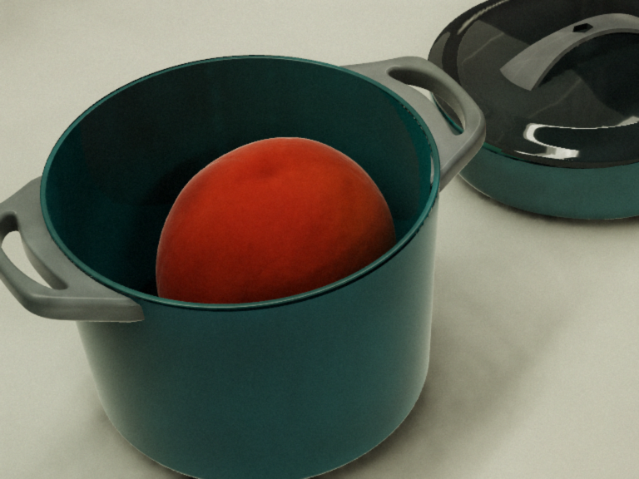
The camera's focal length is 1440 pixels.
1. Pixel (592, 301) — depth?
48.0 centimetres
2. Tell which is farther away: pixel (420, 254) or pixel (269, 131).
Pixel (269, 131)
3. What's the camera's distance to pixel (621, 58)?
52.1 centimetres
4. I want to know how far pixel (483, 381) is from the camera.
45.6 centimetres
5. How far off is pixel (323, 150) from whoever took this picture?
42.6 centimetres
